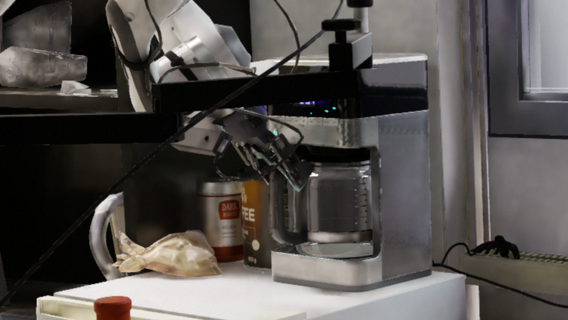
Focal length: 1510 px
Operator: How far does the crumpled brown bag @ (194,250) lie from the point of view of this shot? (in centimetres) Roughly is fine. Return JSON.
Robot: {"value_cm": 253}
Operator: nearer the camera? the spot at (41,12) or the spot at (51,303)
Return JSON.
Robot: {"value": "spot at (51,303)"}
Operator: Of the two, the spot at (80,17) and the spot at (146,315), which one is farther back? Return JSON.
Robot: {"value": "spot at (80,17)"}
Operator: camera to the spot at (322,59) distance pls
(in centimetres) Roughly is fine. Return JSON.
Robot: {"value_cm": 234}
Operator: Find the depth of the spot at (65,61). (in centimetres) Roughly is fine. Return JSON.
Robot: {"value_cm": 274}
